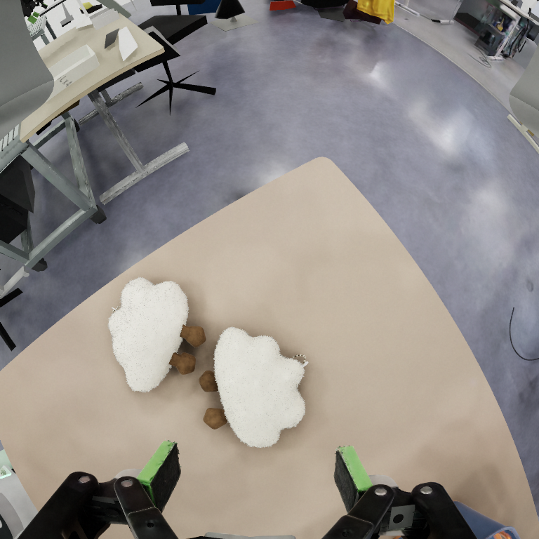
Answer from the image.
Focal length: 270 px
the white plush toy at column 266, row 384 axial distance ahead of gripper: 6.1 cm
gripper translation to point column 65, row 457: Left 23.2 cm, down 11.2 cm, forward 7.6 cm
Image-frame vertical shift to point the fingers at the white plush toy at column 266, row 384: Up
